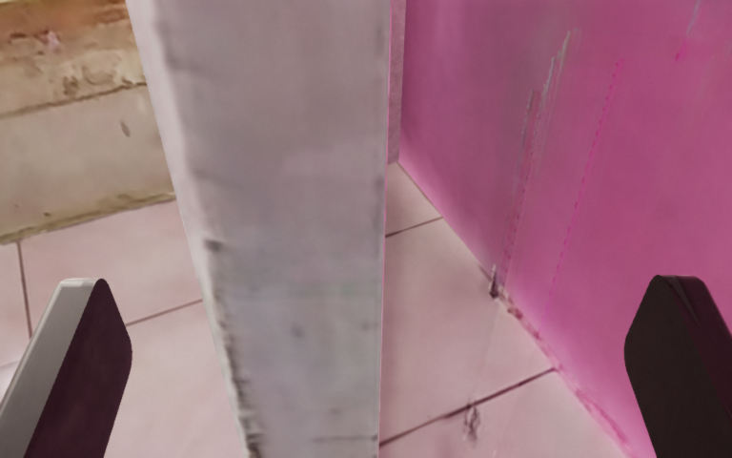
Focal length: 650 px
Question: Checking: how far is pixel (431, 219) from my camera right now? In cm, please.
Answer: About 101.7 centimetres.

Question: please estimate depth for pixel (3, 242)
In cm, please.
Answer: About 97.8 centimetres.

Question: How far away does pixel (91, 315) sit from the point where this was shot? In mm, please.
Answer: About 96 millimetres.

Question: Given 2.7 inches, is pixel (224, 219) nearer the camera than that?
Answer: No.

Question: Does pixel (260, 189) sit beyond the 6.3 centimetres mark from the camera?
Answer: Yes.

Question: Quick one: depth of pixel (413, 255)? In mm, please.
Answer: About 961 millimetres.

